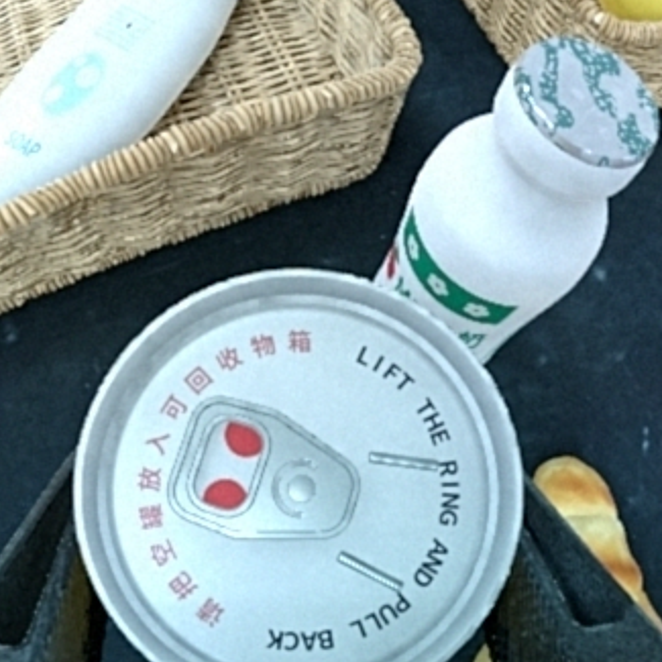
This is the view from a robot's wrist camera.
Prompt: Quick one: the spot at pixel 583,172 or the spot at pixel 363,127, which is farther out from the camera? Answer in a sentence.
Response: Of the spot at pixel 363,127 and the spot at pixel 583,172, the more distant from the viewpoint is the spot at pixel 363,127.

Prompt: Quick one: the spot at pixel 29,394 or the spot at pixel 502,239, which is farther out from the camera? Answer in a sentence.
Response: Of the spot at pixel 502,239 and the spot at pixel 29,394, the more distant from the viewpoint is the spot at pixel 29,394.

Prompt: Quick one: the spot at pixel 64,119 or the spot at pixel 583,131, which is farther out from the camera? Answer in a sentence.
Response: Of the spot at pixel 583,131 and the spot at pixel 64,119, the more distant from the viewpoint is the spot at pixel 64,119.

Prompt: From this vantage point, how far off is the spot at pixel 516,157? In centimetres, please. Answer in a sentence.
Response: The distance between the lens and the spot at pixel 516,157 is 12.8 cm.

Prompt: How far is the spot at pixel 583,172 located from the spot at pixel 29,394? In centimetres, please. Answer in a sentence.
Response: The real-world distance between the spot at pixel 583,172 and the spot at pixel 29,394 is approximately 19.7 cm.

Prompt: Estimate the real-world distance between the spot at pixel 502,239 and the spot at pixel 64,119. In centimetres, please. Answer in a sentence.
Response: The spot at pixel 502,239 and the spot at pixel 64,119 are 15.4 cm apart.

